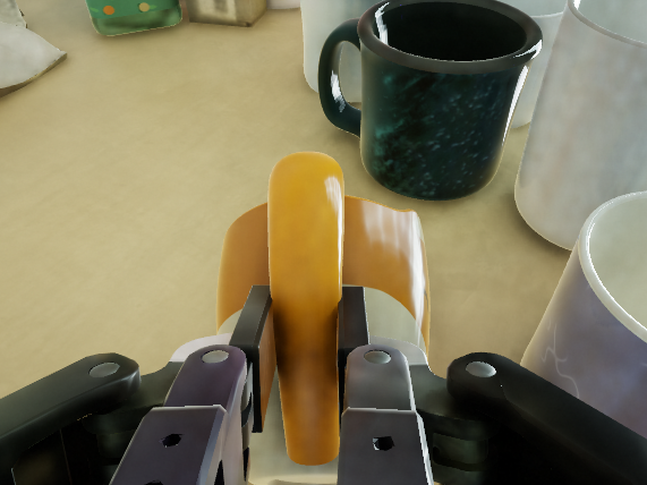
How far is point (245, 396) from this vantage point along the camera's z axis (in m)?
0.099

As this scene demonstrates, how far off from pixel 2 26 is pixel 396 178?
0.357 meters

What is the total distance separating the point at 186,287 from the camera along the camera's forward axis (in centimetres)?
27.0

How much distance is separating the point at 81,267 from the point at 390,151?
18.9cm

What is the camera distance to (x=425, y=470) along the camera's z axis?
0.062 meters

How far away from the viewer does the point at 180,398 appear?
8.4 cm

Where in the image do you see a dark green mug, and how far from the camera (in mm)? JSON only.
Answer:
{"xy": [414, 51], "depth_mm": 331}

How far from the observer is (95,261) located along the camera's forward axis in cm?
28.5

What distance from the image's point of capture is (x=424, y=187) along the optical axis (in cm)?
30.6

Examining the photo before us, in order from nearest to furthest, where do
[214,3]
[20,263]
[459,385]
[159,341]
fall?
[459,385] → [159,341] → [20,263] → [214,3]

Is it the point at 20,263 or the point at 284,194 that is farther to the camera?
the point at 20,263

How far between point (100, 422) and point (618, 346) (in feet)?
0.453

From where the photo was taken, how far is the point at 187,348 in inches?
4.39

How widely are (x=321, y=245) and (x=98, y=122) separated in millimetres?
322

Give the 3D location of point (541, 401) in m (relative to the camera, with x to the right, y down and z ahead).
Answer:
(0.036, 0.026, 0.081)

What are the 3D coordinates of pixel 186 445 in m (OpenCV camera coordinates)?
(-0.018, 0.027, 0.067)

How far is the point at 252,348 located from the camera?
4.16 inches
